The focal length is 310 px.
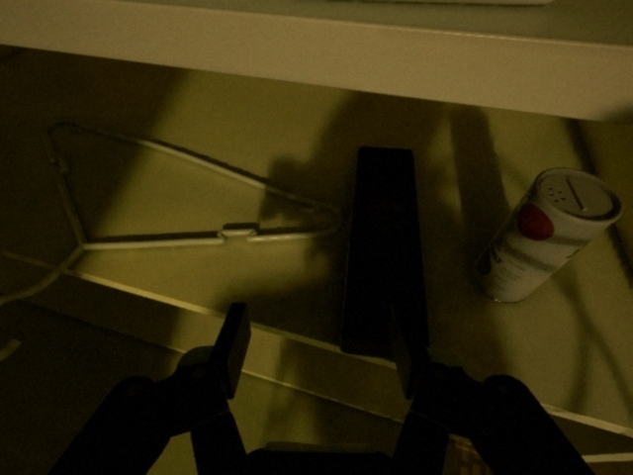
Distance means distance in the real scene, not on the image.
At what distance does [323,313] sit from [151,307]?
31.0 centimetres

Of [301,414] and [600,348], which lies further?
[301,414]

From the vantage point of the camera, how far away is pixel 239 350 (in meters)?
0.132

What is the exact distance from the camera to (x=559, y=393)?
0.184 m

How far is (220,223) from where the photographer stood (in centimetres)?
26.9

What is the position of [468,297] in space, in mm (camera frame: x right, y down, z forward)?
(110, 43, 223)

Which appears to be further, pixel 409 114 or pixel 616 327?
pixel 409 114

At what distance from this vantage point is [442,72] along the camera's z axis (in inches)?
2.36

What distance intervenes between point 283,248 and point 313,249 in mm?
24

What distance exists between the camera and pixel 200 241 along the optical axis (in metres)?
0.251

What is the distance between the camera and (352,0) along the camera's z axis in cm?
6.5

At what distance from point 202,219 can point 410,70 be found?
0.243 metres

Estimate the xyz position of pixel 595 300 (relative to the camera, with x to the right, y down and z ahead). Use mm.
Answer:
(200, 45, 220)

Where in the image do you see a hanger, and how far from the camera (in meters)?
(65, 199), 0.281 meters

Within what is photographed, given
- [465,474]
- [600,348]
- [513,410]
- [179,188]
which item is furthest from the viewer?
[465,474]

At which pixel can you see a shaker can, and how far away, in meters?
[530,243], 0.173 meters

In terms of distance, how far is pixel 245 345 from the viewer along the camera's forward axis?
143 mm

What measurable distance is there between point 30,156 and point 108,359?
25.4cm

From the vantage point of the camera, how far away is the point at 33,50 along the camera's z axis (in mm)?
495
